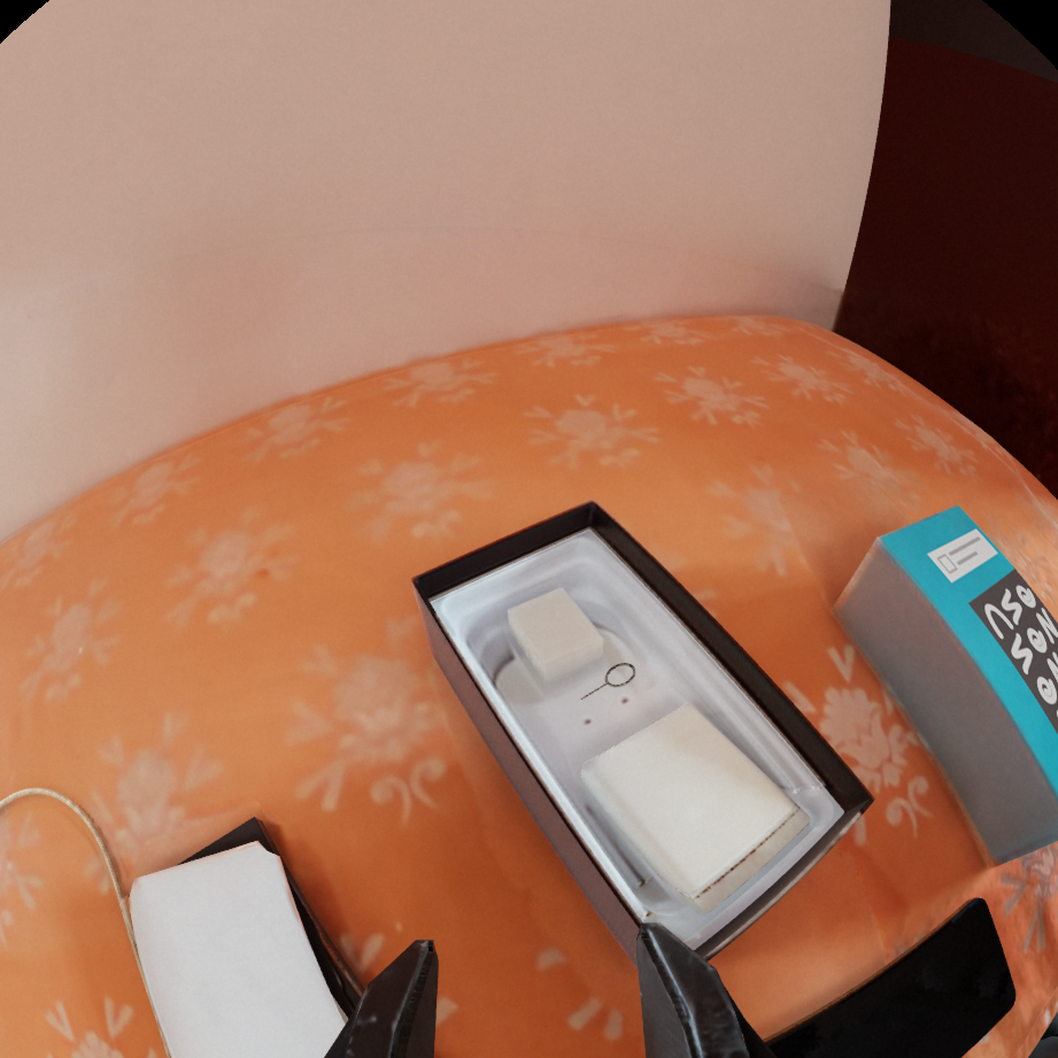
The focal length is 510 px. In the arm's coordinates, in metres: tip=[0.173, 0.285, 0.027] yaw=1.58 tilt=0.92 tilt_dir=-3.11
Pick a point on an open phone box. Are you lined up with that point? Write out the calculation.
Open phone box: pixel (496, 733)
Going straight down, the gripper lands at: (532, 941)
Gap right in the picture: about -0.012 m
Gap up in the picture: about 0.076 m
Picture right, in the arm's axes = (cos(yaw), sin(yaw)) = (cos(1.58), sin(1.58)) = (-0.009, 1.000)
Picture up, in the arm's axes = (-sin(yaw), cos(yaw)) = (-1.000, -0.009)
Move = gap right * picture right + gap up * picture up = -0.012 * (-0.009, 1.000) + 0.076 * (-1.000, -0.009) = (-0.076, -0.013) m
Target = tip + move = (0.173, 0.285) + (-0.076, -0.013) = (0.097, 0.272) m
Distance to move = sqrt((-0.076)^2 + (-0.013)^2) = 0.077 m
Lined up (within 0.02 m)? 0.077 >= 0.02, so no
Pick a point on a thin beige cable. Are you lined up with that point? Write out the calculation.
Thin beige cable: pixel (120, 896)
Going straight down, the gripper lands at: (532, 941)
Gap right in the picture: about -0.200 m
Gap up in the picture: about -0.012 m (measured parallel to the ground, though from here the point appears above the landing spot)
Picture right, in the arm's axes = (cos(yaw), sin(yaw)) = (cos(1.58), sin(1.58)) = (-0.009, 1.000)
Picture up, in the arm's axes = (-sin(yaw), cos(yaw)) = (-1.000, -0.009)
Move = gap right * picture right + gap up * picture up = -0.200 * (-0.009, 1.000) + (-0.012) * (-1.000, -0.009) = (0.014, -0.200) m
Target = tip + move = (0.173, 0.285) + (0.014, -0.200) = (0.187, 0.085) m
Distance to move = sqrt(0.014^2 + (-0.200)^2) = 0.200 m
Lined up (within 0.02 m)? 0.200 >= 0.02, so no
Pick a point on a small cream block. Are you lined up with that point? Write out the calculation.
Small cream block: pixel (553, 642)
Going straight down, the gripper lands at: (532, 941)
Gap right in the picture: about 0.010 m
Gap up in the picture: about 0.116 m
Picture right, in the arm's axes = (cos(yaw), sin(yaw)) = (cos(1.58), sin(1.58)) = (-0.009, 1.000)
Picture up, in the arm's axes = (-sin(yaw), cos(yaw)) = (-1.000, -0.009)
Move = gap right * picture right + gap up * picture up = 0.010 * (-0.009, 1.000) + 0.116 * (-1.000, -0.009) = (-0.116, 0.009) m
Target = tip + move = (0.173, 0.285) + (-0.116, 0.009) = (0.057, 0.294) m
Distance to move = sqrt((-0.116)^2 + 0.009^2) = 0.116 m
Lined up (within 0.02 m)? 0.116 >= 0.02, so no
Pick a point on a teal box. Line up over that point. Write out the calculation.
Teal box: pixel (1053, 731)
Going straight down, the gripper lands at: (532, 941)
Gap right in the picture: about 0.251 m
Gap up in the picture: about 0.037 m
Picture right, in the arm's axes = (cos(yaw), sin(yaw)) = (cos(1.58), sin(1.58)) = (-0.009, 1.000)
Picture up, in the arm's axes = (-sin(yaw), cos(yaw)) = (-1.000, -0.009)
Move = gap right * picture right + gap up * picture up = 0.251 * (-0.009, 1.000) + 0.037 * (-1.000, -0.009) = (-0.039, 0.251) m
Target = tip + move = (0.173, 0.285) + (-0.039, 0.251) = (0.134, 0.536) m
Distance to move = sqrt((-0.039)^2 + 0.251^2) = 0.254 m
Already lined up (within 0.02 m)? 0.254 >= 0.02, so no
